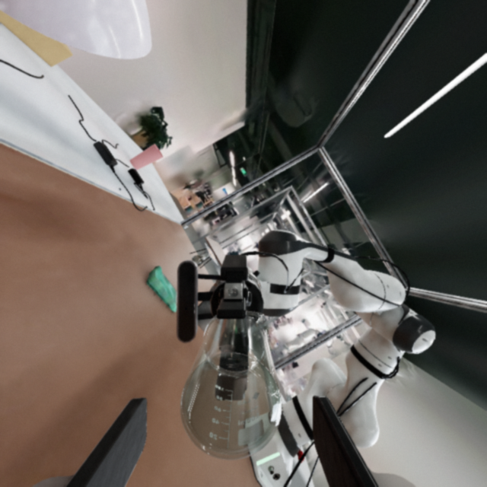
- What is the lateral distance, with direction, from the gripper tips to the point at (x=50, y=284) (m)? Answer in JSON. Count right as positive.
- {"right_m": -0.306}
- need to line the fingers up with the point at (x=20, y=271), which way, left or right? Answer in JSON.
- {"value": "left"}
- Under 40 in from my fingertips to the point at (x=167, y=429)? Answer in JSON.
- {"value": true}
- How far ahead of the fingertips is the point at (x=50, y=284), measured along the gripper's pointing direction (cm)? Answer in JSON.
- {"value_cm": 21.1}
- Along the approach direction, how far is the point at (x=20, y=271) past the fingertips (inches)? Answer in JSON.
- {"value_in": 7.2}
